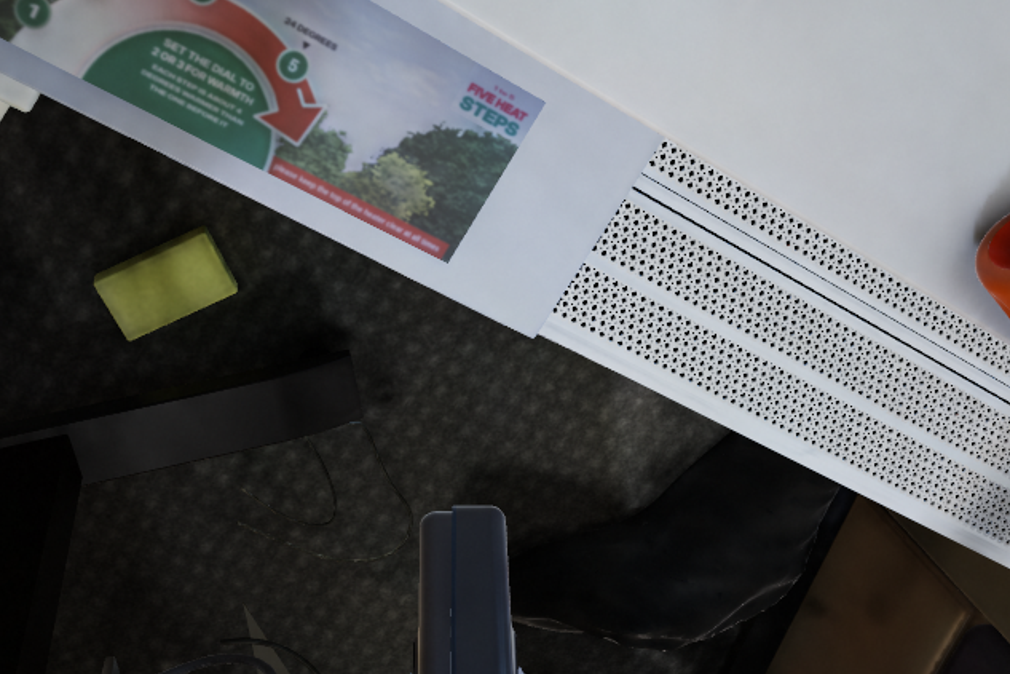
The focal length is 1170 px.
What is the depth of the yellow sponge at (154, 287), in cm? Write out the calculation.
Physical size ~ 11.7 cm
Edges: (108, 309), (223, 257)
Size in pixels = sqrt((223 - 108)**2 + (309 - 257)**2) = 126 px
Depth = focal length * physical size / size in pixels = 1170 * 11.7 / 126 = 108.6 cm
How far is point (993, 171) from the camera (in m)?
0.312
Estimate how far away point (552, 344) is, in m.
1.212
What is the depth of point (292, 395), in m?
1.098
